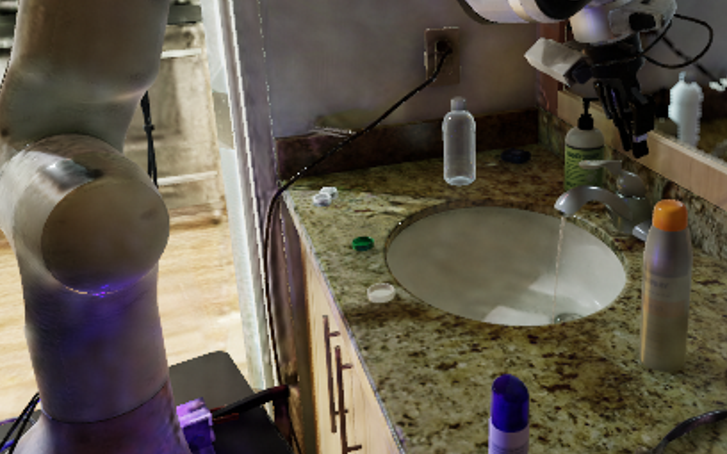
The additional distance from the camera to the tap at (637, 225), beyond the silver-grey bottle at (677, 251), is 14.8 inches.
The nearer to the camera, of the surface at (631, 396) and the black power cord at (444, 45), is the surface at (631, 396).
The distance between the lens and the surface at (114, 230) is 23.3 inches.
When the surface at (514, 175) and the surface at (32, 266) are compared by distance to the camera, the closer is the surface at (32, 266).
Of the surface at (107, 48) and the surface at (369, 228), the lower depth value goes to the surface at (107, 48).
